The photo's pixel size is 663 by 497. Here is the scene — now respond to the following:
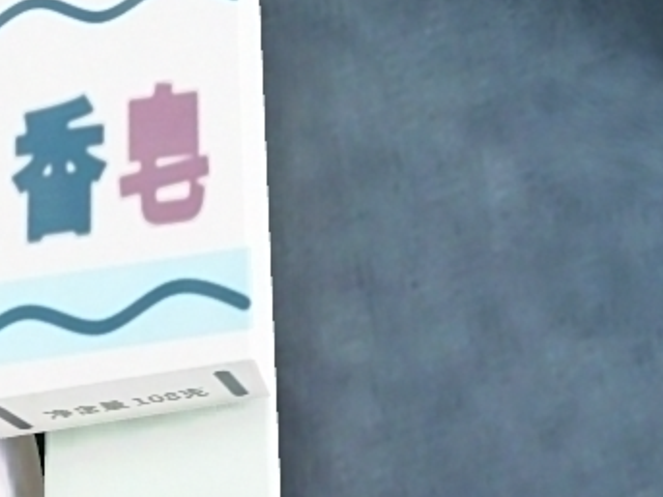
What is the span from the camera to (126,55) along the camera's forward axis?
0.798ft

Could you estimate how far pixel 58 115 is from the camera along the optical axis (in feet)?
0.783

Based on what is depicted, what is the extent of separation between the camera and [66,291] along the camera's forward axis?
224 mm

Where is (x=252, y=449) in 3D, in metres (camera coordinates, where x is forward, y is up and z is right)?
(0.241, -0.043, -0.017)

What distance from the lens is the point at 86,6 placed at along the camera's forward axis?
24.8cm

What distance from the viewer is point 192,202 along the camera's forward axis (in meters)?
0.229

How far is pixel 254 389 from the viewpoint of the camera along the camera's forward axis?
23.6 centimetres

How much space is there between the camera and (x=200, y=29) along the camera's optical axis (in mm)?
244

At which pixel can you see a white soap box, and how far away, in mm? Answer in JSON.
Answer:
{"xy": [118, 263], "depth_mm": 225}

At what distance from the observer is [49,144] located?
0.236m

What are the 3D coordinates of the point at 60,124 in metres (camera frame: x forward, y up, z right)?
(0.238, 0.026, -0.058)
